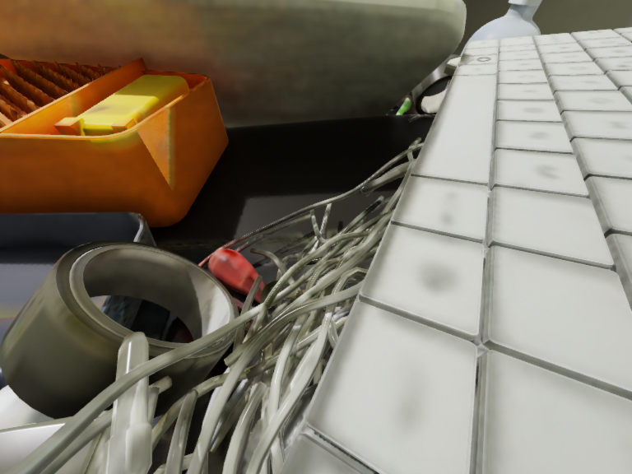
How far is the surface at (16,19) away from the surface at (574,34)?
Roughly 27.4 centimetres
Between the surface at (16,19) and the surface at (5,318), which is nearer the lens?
The surface at (5,318)
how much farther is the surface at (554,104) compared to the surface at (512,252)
Roughly 3.1 centimetres
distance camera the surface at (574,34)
Roughly 11.3 centimetres
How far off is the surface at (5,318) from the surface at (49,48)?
Roughly 14.5 centimetres
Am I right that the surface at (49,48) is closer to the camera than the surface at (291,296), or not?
No
